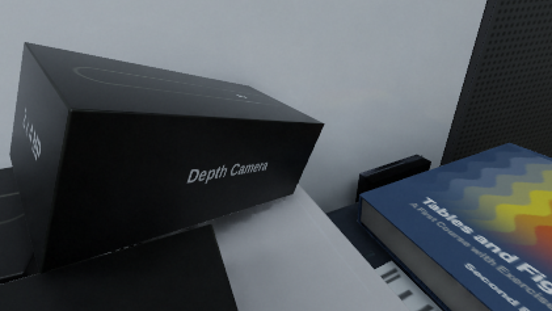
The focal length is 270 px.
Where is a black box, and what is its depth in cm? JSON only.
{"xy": [76, 160], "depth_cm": 10.2}
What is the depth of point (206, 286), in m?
0.104
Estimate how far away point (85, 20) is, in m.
0.247
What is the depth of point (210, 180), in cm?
16.3
